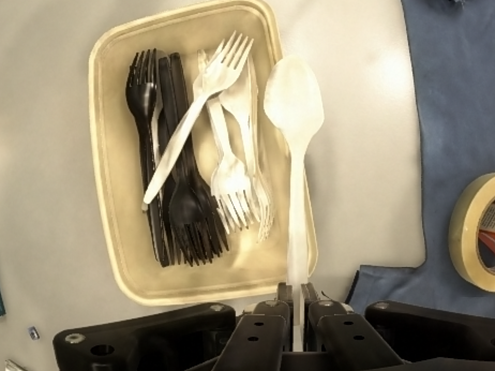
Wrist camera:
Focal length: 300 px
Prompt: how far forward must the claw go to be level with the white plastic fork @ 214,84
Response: That'd be 2.8 in.

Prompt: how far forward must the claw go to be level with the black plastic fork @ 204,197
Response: That'd be 3.2 in.

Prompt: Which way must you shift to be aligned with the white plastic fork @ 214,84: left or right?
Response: I'd say left.

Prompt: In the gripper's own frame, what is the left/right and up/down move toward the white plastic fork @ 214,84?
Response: It's 2.4 in to the left and 5.6 in up.

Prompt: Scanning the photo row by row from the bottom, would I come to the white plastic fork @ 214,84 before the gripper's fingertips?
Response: No.

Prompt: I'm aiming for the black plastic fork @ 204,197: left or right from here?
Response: That's left.

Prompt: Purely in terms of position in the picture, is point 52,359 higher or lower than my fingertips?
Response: Point 52,359 is lower in the picture.

